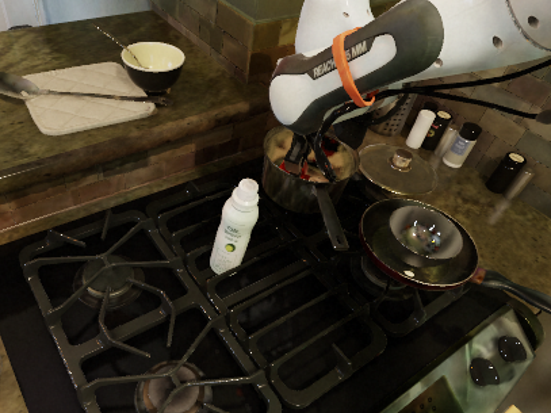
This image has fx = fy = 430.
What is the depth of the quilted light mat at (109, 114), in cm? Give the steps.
True size: about 20.7 cm
Opposite edges: (31, 114), (155, 114)
Size in pixels = 155 - 31 = 124 px
Depth = focal length * true size / size in pixels = 430 * 20.7 / 124 = 71.8 cm
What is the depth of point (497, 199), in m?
0.99
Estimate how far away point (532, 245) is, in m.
0.90
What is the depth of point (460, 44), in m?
0.35
